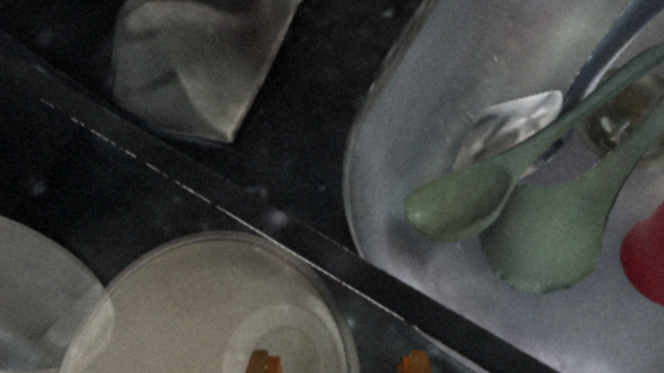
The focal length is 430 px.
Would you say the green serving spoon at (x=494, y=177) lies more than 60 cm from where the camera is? No.
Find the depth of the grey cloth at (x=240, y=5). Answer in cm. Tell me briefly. The camera is 18.3 cm from the grey cloth at (x=240, y=5).
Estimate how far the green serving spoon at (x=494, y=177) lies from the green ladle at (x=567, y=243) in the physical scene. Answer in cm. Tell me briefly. 5.8 cm
